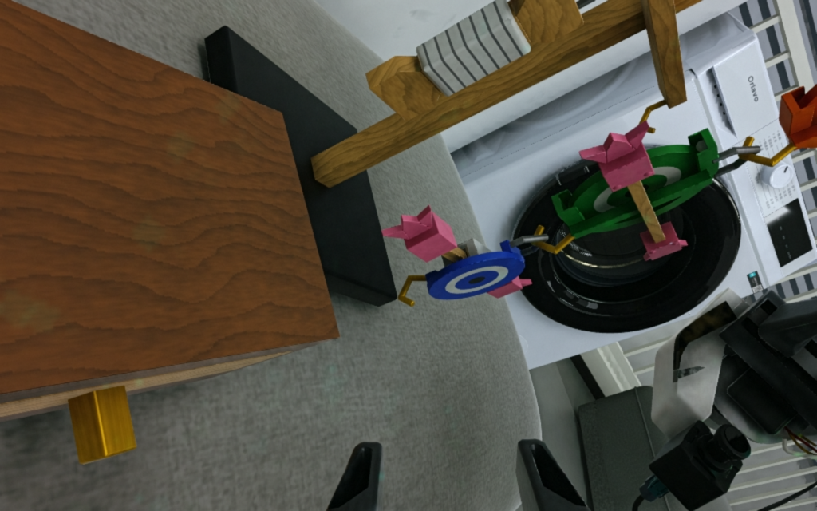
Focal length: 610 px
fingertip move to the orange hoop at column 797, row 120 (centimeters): right 13.4, up 5.9, forward 11.8
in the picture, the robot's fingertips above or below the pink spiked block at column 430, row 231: below
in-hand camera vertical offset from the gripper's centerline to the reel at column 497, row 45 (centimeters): up 8.4
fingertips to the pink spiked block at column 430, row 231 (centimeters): 11.8
